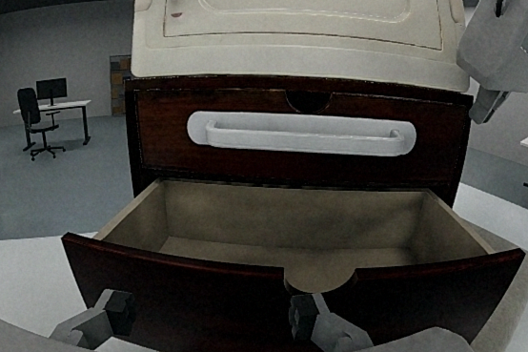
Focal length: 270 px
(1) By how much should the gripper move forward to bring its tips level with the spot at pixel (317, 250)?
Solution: 0.153 meters.
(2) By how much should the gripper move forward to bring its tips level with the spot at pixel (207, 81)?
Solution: 0.138 meters.
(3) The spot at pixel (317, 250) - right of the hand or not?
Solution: Yep.
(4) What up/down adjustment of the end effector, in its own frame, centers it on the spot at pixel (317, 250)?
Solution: 0.068 meters down.
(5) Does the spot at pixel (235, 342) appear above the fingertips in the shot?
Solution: Nope.
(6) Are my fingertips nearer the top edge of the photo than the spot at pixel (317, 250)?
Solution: Nope.
